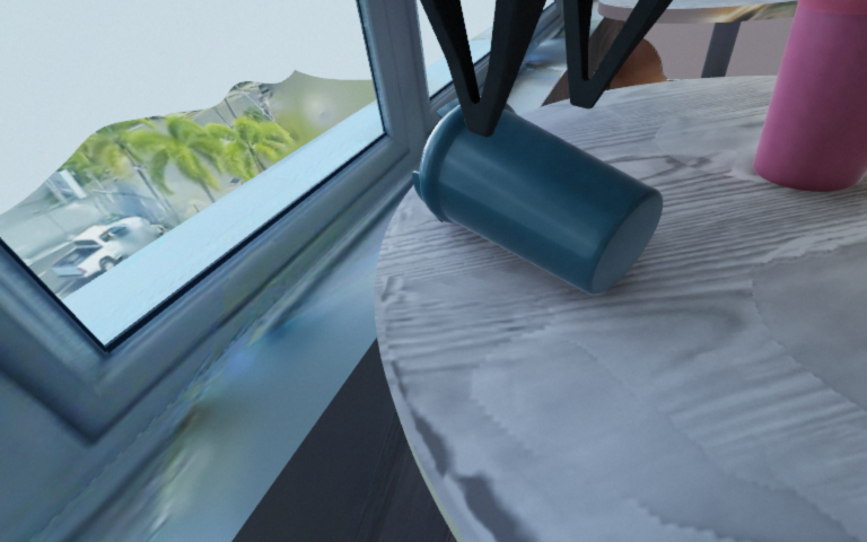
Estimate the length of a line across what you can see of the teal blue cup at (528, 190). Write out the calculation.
Physical size ≈ 12.3 cm
Opposite edges: (449, 148), (642, 252)
Apparent size = √((642 − 449)² + (252 − 148)²) = 219 px
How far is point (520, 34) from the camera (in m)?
0.152
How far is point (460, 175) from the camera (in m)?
0.238
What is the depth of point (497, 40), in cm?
15.7
